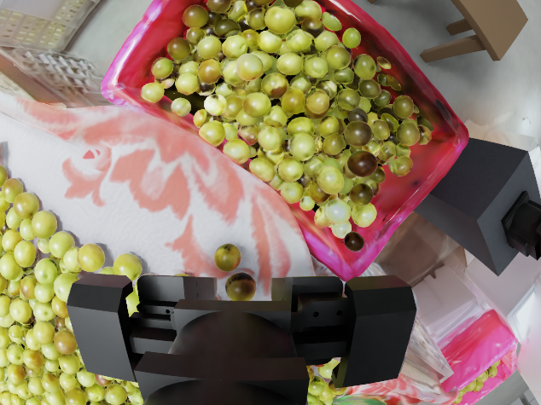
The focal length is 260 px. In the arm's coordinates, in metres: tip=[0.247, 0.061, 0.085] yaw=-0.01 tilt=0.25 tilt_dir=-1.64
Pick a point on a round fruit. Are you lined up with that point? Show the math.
Round fruit: pixel (238, 283)
Going straight down, the gripper lands at: (246, 248)
Gap right in the picture ≈ -0.007 m
Gap up in the picture ≈ -0.023 m
Picture right, in the arm's axes = (cos(yaw), sin(yaw)) = (cos(-0.01), sin(-0.01)) = (1.000, -0.010)
Picture up, in the arm's axes = (-sin(yaw), cos(yaw)) = (0.010, 1.000)
Move = gap right × picture right + gap up × picture up = -0.007 × (1.000, -0.010) + (-0.023) × (0.010, 1.000) = (-0.007, -0.023) m
Goal = tip + move = (0.247, 0.061) + (-0.007, -0.023) = (0.240, 0.038) m
Distance to move = √((-0.007)² + (-0.023)²) = 0.024 m
Lined up (within 0.02 m)? 0.024 ≥ 0.02, so no
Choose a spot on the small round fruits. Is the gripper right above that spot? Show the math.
Small round fruits: pixel (328, 148)
Going straight down, the gripper lands at: (246, 248)
Gap right in the picture ≈ 0.097 m
Gap up in the picture ≈ 0.094 m
Picture right, in the arm's axes = (cos(yaw), sin(yaw)) = (cos(-0.01), sin(-0.01)) = (1.000, -0.010)
Picture up, in the arm's axes = (-sin(yaw), cos(yaw)) = (0.010, 1.000)
Move = gap right × picture right + gap up × picture up = 0.097 × (1.000, -0.010) + 0.094 × (0.010, 1.000) = (0.098, 0.093) m
Goal = tip + move = (0.247, 0.061) + (0.098, 0.093) = (0.345, 0.154) m
Distance to move = √(0.098² + 0.093²) = 0.135 m
Lined up (within 0.02 m)? 0.135 ≥ 0.02, so no
